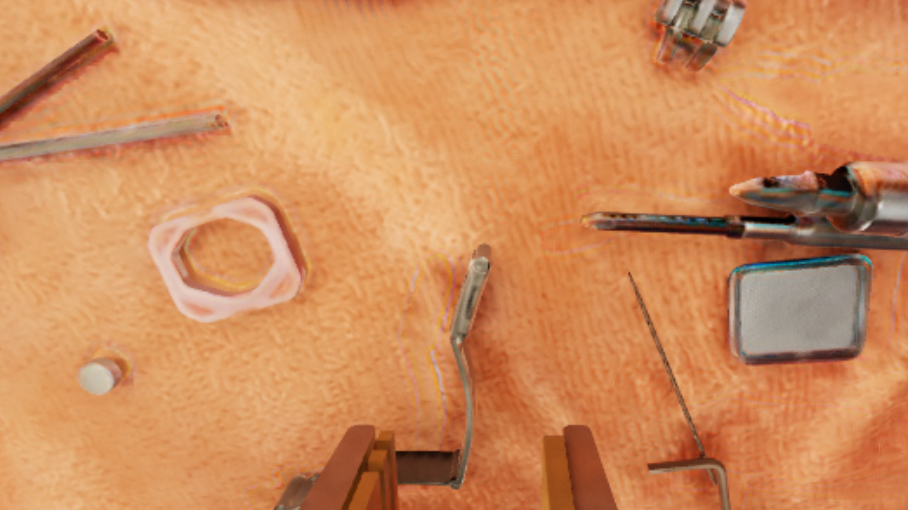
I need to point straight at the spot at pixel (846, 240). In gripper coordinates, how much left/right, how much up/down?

Aligning the claw with the spot at pixel (846, 240) in the gripper's own frame takes 6.1 cm to the right and 3.2 cm up.

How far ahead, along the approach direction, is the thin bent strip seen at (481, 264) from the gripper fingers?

Something like 1.1 cm.

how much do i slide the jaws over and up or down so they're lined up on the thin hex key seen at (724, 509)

4.8 cm to the right and 2.3 cm down, then it's aligned.

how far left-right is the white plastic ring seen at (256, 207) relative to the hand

About 3.7 cm to the left, I think.

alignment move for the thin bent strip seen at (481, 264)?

0.1 cm to the right and 2.9 cm up to line up with the thin bent strip seen at (481, 264).

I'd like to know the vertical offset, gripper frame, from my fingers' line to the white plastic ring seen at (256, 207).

It's 3.7 cm up.

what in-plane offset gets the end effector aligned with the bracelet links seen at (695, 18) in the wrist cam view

Needs 3.4 cm to the right and 6.7 cm up to point at the bracelet links seen at (695, 18).

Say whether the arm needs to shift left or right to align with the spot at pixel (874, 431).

The spot at pixel (874, 431)? right.

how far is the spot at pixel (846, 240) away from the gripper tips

Approximately 7.0 cm.

